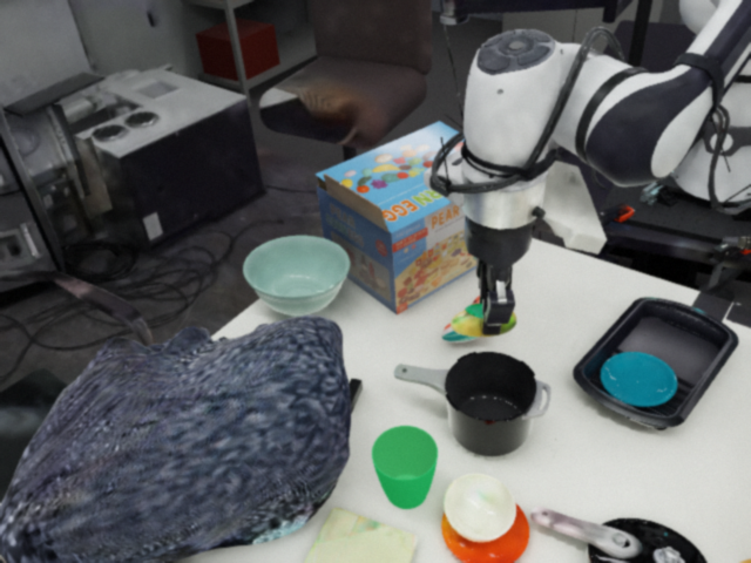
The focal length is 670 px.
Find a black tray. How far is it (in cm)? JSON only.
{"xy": [657, 323], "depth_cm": 102.2}
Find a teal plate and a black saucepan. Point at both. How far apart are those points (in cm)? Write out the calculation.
Teal plate: pixel (631, 386), depth ≈ 92.0 cm
Black saucepan: pixel (502, 392), depth ≈ 91.6 cm
Difference across the image ≈ 17.9 cm
Depth difference = 92.0 - 91.6 = 0.4 cm
Distance = √(difference across the image² + depth difference²) = √(17.9² + 0.4²) = 17.9 cm
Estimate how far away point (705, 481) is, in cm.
80.6
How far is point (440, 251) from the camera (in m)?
1.068
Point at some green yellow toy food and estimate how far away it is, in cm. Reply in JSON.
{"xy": [469, 321], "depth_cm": 82.3}
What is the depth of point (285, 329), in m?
0.799
